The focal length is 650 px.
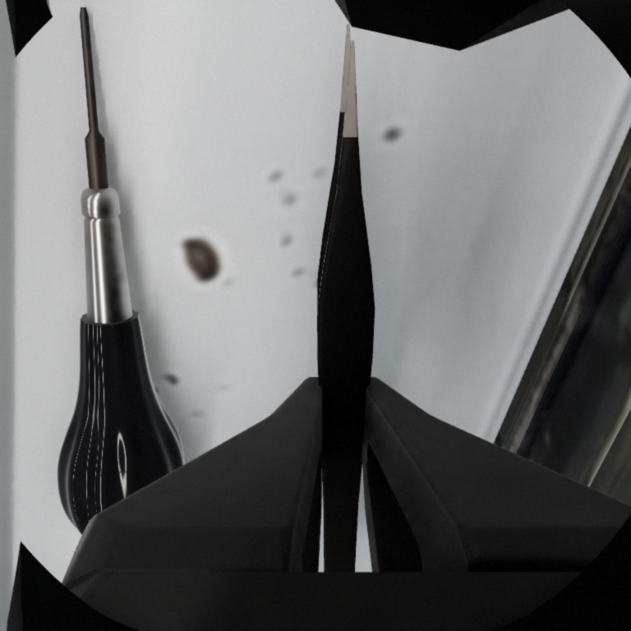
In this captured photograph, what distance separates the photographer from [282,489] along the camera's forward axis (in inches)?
2.61

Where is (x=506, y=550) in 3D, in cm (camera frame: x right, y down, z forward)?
(1.6, 2.0, 5.5)

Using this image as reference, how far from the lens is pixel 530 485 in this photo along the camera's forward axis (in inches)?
2.65

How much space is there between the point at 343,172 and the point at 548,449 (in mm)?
107

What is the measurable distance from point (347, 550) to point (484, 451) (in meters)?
0.08

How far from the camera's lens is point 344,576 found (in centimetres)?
5.2

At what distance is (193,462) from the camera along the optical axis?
0.07 m

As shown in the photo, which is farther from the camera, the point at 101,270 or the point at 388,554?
the point at 101,270

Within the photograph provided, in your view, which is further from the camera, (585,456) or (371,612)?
(585,456)

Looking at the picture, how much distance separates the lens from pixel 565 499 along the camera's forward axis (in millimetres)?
63

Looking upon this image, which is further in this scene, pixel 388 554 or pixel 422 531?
pixel 388 554

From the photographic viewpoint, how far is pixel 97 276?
5.25 inches

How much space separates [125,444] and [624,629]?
133mm

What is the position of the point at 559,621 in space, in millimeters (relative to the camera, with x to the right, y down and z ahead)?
(6, 7, 16)

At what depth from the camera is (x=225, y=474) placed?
7.1 cm

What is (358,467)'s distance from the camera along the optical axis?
0.14 m

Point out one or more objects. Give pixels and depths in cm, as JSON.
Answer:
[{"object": "black screwdriver", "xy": [120, 397], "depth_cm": 13.8}, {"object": "black tweezers", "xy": [352, 290], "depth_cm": 10.8}]
